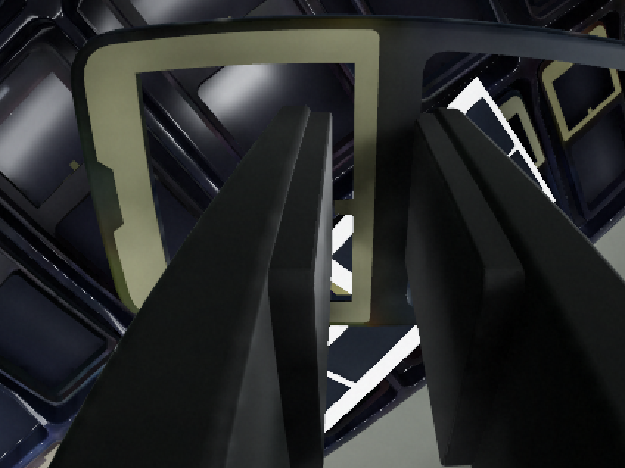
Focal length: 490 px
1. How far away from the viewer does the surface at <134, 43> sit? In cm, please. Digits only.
5.9
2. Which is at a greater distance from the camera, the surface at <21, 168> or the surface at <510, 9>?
surface at <510, 9>
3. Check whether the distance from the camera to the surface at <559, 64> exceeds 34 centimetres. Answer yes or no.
no
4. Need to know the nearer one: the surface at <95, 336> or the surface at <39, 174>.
surface at <39, 174>
